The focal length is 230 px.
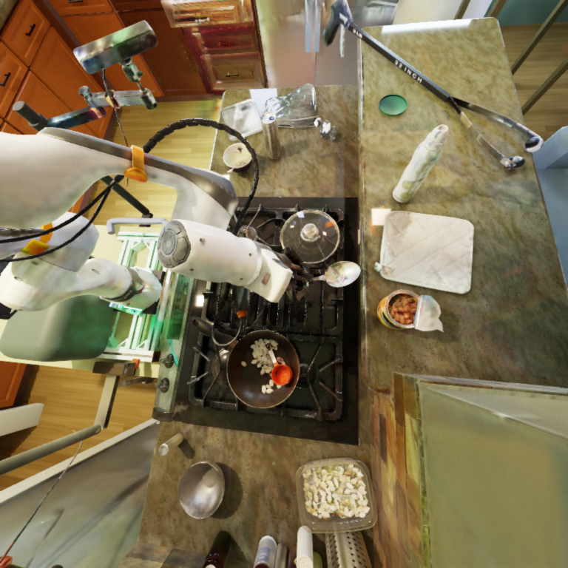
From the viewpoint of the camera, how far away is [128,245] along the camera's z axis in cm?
94.7

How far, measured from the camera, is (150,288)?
0.821 metres

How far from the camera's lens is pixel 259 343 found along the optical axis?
666 millimetres

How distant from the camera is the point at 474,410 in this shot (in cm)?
28.2

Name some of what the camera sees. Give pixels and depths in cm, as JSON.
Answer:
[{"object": "white spray bottle", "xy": [410, 180], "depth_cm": 55.0}, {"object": "pan", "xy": [248, 384], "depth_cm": 64.6}, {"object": "stove grate", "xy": [192, 382], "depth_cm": 66.8}, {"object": "flat rectangular slab", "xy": [442, 252], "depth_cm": 57.4}, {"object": "metal spoon", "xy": [338, 276], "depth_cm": 58.8}]

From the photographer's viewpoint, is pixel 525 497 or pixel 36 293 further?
pixel 36 293

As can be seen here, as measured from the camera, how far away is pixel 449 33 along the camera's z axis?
2.581 ft

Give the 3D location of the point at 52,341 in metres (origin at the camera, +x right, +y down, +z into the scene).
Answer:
(-0.682, 0.168, 0.669)

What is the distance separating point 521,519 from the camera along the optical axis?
21.6 centimetres

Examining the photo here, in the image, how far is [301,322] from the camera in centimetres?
73.8

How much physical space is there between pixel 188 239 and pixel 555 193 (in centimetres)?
194.3

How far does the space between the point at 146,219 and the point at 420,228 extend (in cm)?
102.7

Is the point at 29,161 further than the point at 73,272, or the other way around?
the point at 73,272

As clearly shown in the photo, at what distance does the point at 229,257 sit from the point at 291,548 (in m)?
0.779

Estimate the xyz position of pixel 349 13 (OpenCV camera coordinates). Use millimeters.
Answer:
(234, -966, 814)

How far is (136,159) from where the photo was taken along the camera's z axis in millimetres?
313

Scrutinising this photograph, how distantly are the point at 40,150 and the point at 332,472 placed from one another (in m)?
0.848

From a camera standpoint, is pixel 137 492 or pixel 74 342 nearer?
pixel 74 342
